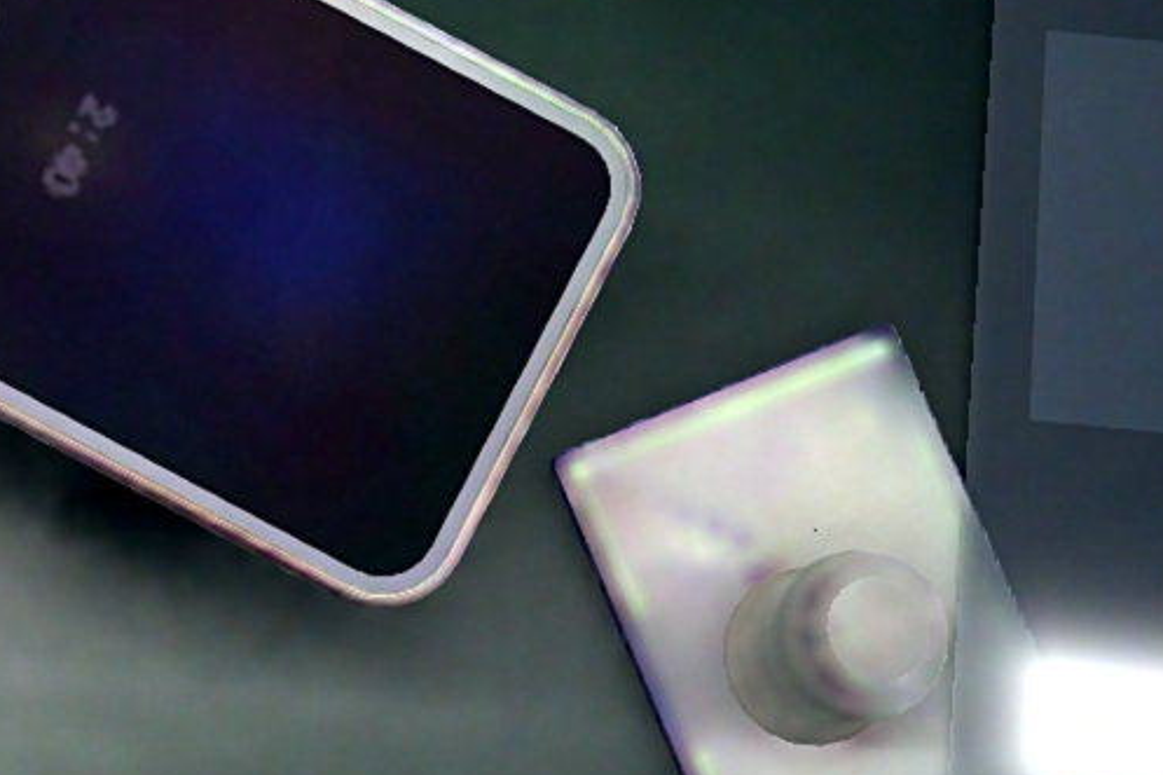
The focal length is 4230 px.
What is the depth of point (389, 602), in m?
0.58
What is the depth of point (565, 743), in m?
0.64
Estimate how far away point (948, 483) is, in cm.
64.8
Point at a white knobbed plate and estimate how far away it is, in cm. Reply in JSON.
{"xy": [742, 609], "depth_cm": 64.1}
